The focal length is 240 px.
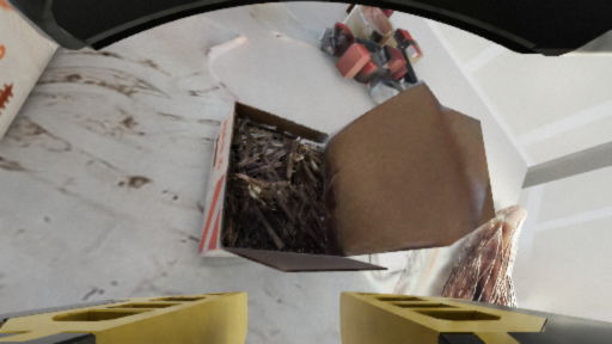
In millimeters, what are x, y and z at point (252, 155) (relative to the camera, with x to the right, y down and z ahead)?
(-39, -12, 176)

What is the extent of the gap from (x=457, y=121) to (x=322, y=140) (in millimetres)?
105

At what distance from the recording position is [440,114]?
0.531ft

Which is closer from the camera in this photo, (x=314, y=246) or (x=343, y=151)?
(x=314, y=246)

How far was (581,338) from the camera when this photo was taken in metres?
0.025

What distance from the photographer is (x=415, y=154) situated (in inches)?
6.31

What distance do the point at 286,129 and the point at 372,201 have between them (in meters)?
0.092

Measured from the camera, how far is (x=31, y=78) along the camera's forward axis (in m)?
0.161

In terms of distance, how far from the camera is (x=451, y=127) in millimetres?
154

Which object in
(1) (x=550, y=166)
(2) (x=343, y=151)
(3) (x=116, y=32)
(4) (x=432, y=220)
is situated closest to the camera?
(3) (x=116, y=32)

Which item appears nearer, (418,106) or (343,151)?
(418,106)

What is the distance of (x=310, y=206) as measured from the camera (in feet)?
0.575

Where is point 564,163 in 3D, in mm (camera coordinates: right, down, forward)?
(603, -21, 565)

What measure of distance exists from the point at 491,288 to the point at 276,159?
269mm

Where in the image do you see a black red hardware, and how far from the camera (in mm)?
[341, 43], 325 mm

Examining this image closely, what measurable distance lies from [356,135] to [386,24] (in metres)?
0.297

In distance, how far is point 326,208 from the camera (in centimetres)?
19.1

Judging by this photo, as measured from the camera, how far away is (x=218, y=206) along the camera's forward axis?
149mm
